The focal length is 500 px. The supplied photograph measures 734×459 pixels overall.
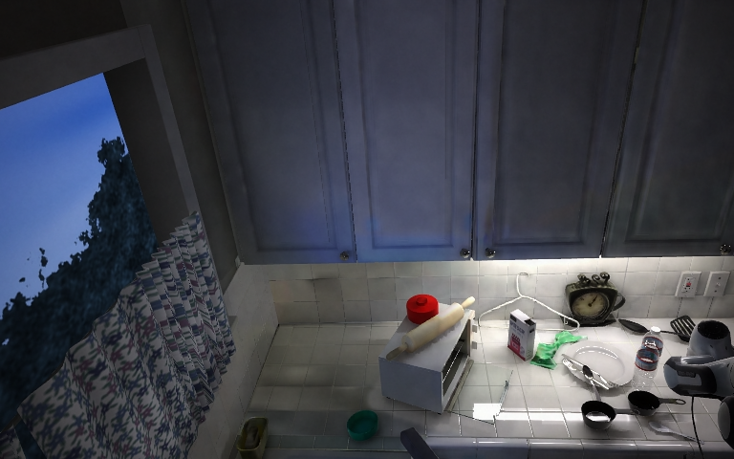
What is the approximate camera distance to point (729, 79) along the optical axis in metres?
1.271

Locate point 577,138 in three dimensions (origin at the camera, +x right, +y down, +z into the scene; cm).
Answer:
(58.5, -25.3, 137.8)

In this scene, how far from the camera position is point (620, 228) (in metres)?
1.493

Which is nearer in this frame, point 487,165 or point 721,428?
point 721,428

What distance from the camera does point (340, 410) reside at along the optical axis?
67.56 inches

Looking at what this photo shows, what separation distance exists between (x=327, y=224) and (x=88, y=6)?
0.849 m

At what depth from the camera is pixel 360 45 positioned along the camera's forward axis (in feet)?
4.332

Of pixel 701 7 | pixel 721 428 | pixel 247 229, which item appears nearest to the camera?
pixel 721 428

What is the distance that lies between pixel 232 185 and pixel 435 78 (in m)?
0.693

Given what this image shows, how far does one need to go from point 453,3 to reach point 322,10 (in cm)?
33.4

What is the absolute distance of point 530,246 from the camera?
5.091 ft

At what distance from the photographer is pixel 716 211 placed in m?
1.441

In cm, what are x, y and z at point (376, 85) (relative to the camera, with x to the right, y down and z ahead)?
(2.5, -39.4, 136.0)

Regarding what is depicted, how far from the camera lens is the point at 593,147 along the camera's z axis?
1.394 metres

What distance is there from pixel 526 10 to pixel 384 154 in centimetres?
52.2

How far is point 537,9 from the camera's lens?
4.051ft

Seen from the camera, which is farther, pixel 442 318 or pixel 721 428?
pixel 442 318
